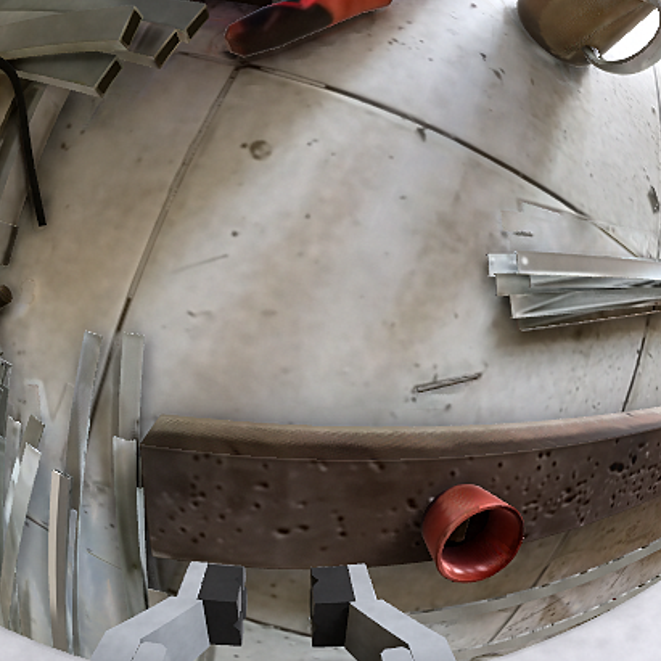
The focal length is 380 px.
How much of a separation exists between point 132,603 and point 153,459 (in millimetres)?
120

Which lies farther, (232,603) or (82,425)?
(82,425)

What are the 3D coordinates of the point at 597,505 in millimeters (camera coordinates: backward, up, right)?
(-166, -102, 158)

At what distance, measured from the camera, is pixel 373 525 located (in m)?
0.15

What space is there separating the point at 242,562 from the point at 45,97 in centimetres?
26.5

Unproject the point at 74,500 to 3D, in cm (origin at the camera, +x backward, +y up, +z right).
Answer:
(-16.6, -10.1, -14.4)

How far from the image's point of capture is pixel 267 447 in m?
0.15

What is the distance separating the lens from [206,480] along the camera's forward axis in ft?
0.48

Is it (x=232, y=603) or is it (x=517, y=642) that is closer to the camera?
(x=232, y=603)

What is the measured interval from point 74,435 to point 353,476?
5.79 inches

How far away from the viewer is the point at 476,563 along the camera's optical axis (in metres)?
0.14

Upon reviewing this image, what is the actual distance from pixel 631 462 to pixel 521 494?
8.6cm

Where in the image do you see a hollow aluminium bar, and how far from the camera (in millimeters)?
(74, 29), 104 millimeters

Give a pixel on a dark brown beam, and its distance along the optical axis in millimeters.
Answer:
(269, 483), 148 millimeters

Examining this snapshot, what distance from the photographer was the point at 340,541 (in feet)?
0.50

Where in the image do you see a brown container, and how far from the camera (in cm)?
[566,8], 14.0 cm

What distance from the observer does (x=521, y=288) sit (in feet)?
0.59

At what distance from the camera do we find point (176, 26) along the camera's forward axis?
12.2 centimetres

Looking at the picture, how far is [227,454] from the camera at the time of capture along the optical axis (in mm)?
147

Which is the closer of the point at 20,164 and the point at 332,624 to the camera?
the point at 332,624
